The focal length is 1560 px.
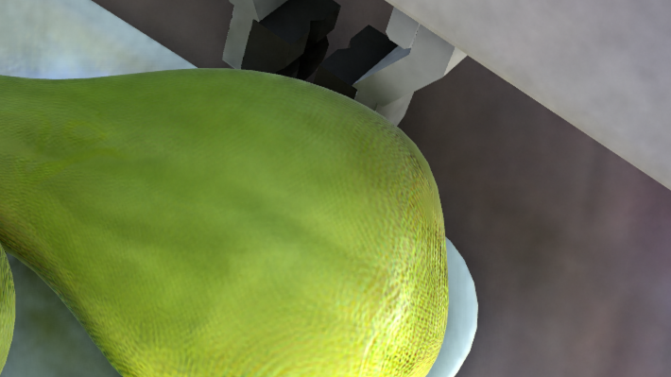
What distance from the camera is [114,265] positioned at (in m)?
0.272

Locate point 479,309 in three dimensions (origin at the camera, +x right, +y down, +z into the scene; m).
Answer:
(0.029, 0.025, 0.319)

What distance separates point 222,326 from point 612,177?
10.7 cm

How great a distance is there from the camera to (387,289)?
0.266m

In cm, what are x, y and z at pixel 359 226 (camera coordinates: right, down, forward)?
(0.4, 0.6, 26.7)

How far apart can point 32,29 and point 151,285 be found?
0.291 ft

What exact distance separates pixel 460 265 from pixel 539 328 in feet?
0.090

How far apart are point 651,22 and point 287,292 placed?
74 mm

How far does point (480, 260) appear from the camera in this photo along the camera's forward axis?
324mm

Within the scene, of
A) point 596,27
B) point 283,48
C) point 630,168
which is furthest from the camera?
point 630,168

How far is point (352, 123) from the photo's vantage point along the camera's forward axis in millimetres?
281

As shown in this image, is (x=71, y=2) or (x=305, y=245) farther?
(x=71, y=2)

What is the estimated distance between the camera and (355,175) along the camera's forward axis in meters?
0.272

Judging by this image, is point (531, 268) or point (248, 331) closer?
point (248, 331)

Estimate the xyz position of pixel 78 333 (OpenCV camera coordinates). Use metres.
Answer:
(-0.051, 0.029, 0.313)

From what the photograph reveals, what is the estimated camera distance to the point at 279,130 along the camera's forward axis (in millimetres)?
275

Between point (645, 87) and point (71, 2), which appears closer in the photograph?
point (645, 87)

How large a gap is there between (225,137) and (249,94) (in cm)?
1.3

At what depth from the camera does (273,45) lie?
311 mm

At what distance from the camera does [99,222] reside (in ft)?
0.904

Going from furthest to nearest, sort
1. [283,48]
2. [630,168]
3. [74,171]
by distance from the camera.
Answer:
[630,168], [283,48], [74,171]

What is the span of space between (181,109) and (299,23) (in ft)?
0.137

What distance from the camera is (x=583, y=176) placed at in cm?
33.2
